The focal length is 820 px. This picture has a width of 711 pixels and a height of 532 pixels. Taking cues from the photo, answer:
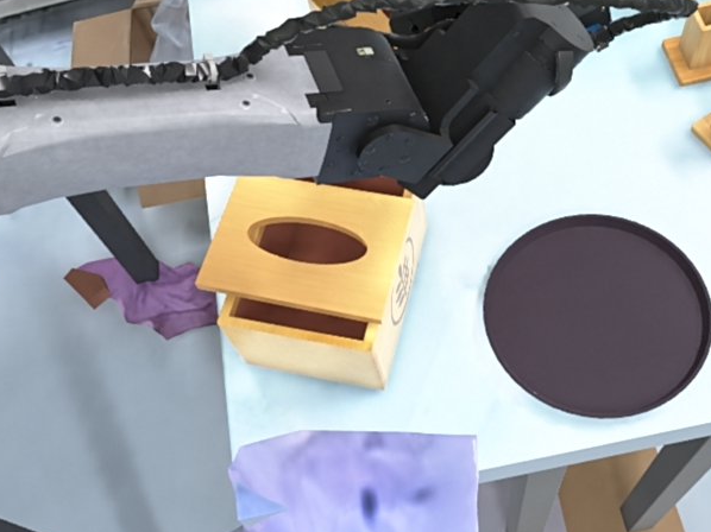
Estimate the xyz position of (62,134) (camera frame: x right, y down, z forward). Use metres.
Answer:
(-0.136, -0.061, 0.391)

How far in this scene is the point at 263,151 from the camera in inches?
17.36

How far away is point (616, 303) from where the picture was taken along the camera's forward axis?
66.1 centimetres

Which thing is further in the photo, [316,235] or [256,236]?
[316,235]

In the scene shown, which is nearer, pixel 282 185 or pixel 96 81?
pixel 96 81

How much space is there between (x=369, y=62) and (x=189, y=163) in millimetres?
114

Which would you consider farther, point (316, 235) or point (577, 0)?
point (316, 235)

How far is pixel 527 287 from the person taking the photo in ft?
2.23

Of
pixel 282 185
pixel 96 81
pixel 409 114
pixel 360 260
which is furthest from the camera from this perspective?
pixel 282 185

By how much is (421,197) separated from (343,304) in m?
0.11

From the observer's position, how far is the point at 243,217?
64.0 centimetres

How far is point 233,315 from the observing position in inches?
24.49

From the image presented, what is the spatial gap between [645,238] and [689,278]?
4.9 centimetres

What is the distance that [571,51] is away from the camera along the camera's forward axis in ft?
1.50

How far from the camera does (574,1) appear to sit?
399mm

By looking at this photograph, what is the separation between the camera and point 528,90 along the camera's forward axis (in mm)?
477

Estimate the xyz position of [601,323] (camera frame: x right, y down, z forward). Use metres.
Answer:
(0.197, 0.046, 0.654)

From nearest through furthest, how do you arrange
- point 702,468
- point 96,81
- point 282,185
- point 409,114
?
point 96,81
point 409,114
point 282,185
point 702,468

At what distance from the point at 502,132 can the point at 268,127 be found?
0.15 meters

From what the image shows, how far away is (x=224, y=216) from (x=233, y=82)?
226mm

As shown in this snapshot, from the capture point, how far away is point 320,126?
43.4 centimetres

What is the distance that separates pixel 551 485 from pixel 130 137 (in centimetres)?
61.2

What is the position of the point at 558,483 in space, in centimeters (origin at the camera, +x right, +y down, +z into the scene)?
(21.1, 22.7, 84.5)
